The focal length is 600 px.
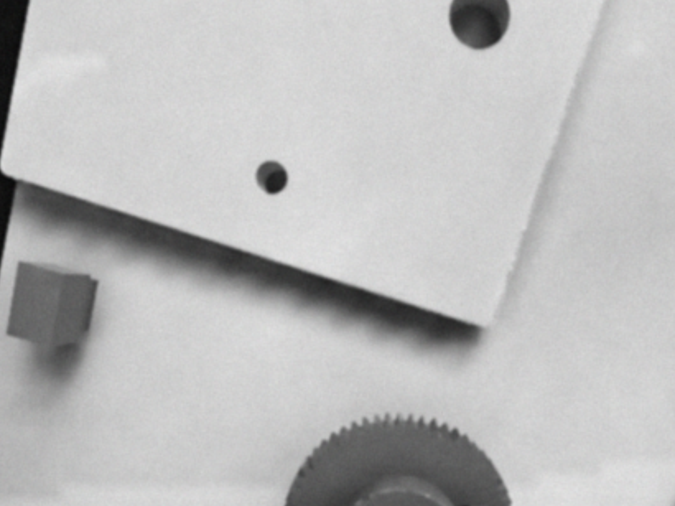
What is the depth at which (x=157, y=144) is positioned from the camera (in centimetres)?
18.9

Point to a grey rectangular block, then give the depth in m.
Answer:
(38, 310), 0.177 m

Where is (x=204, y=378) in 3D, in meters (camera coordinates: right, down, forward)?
(-0.042, 0.044, 0.198)

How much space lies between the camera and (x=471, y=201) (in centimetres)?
18.0

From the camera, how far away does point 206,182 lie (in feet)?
0.615

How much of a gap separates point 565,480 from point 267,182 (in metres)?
0.138

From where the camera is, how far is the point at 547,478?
0.607ft

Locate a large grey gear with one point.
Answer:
(418, 475)

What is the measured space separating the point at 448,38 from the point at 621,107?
58 millimetres

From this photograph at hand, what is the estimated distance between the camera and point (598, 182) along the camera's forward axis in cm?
19.0

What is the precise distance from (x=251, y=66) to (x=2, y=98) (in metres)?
0.084

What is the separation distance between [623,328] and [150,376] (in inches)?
6.14

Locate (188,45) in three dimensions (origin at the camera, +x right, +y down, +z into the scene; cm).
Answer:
(-3.9, -5.2, 19.0)

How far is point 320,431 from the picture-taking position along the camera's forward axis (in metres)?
0.193

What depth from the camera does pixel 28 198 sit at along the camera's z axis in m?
0.206

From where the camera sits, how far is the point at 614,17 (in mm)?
193
